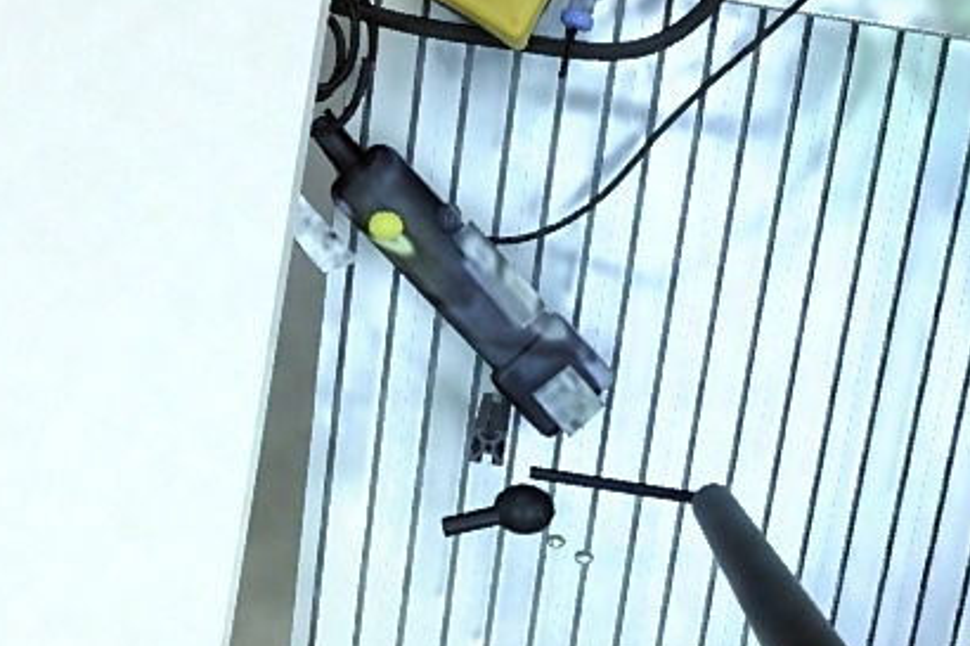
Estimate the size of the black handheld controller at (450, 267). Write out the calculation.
Actual size: about 24.0 cm
Edge pixels: (327, 135), (592, 418)
Size in pixels = sqrt((592 - 327)^2 + (418 - 135)^2) = 388 px
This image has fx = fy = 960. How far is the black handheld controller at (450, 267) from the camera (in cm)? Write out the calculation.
Depth = focal length * actual size / size in pixels = 960 * 24.0 / 388 = 59.4 cm
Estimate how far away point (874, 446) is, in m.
0.666
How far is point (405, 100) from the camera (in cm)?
61.4
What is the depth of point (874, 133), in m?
0.630
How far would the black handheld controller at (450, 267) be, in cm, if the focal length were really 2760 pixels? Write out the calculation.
Depth = focal length * actual size / size in pixels = 2760 * 24.0 / 388 = 170.7 cm
